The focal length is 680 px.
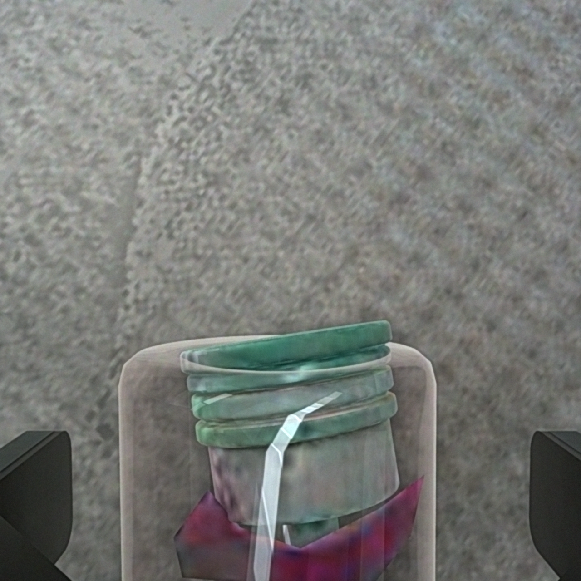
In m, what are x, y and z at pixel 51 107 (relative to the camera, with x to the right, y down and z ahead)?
(-0.054, -0.041, 0.152)

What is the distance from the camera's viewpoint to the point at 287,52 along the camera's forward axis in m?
0.15

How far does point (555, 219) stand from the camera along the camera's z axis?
154mm

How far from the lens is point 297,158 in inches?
6.04

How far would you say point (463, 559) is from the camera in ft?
0.52

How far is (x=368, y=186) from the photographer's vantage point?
154mm

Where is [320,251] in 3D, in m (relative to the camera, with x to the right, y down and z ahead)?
(0.007, -0.009, 0.154)

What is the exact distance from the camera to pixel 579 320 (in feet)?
0.51

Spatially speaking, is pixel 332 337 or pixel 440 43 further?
pixel 440 43

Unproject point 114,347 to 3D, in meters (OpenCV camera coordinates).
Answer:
(-0.040, 0.013, 0.155)

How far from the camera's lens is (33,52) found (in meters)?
0.15

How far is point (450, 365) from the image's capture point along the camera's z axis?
0.512 feet

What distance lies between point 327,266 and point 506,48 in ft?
0.21

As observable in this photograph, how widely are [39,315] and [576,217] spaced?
4.90 inches

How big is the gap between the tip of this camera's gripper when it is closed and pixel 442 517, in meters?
0.04

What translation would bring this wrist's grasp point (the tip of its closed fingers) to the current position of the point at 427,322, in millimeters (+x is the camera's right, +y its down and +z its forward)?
(30, -28, 23)

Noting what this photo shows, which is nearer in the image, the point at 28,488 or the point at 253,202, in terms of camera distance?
the point at 28,488

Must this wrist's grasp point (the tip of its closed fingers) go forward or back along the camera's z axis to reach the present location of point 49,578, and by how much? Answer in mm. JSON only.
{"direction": "back", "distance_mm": 78}

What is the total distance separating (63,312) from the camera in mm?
155

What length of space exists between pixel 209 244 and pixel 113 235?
0.02 m

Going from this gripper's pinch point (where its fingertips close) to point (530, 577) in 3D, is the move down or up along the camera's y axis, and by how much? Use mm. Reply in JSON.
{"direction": "down", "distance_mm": 31}

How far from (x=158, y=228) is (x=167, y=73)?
0.04 metres

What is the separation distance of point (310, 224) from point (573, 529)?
0.08m

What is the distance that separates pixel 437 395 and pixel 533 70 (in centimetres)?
7.7
